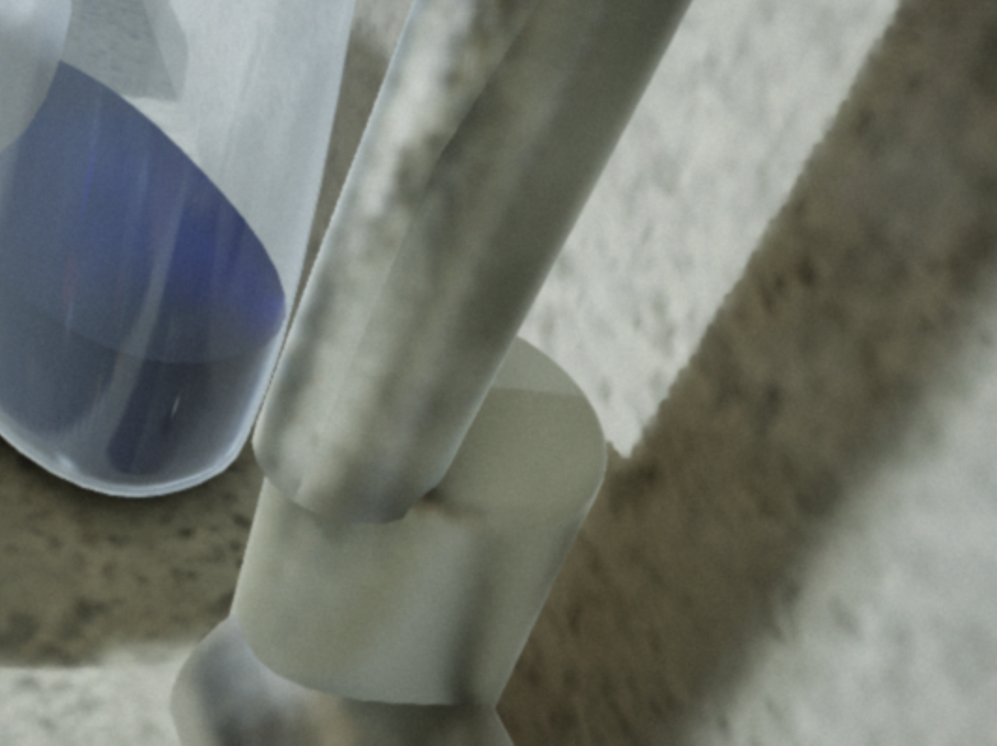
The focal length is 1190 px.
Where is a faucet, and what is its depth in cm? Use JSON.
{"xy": [492, 118], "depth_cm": 11.1}
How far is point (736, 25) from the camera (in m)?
0.170
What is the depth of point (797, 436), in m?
0.158
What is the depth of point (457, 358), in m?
0.131
